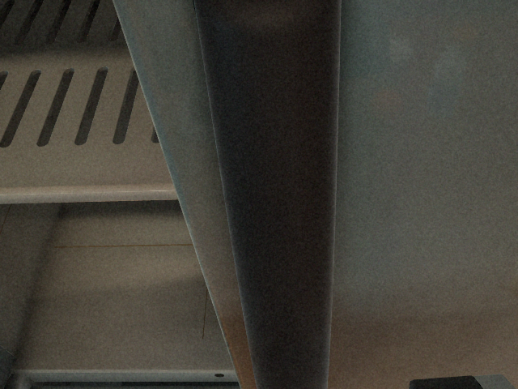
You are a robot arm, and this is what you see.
> The point at (450, 345) sideways from the fingers: how far in cm? Round it. Digits only. Positive means left.
-6
> In this picture, the point at (338, 263) is left of the gripper or right?
right
> Would the gripper have to move left or right to meet the point at (434, 339)?
right
> how far ahead along the gripper direction is the point at (450, 345)
[cm] Round it. Digits only.
9
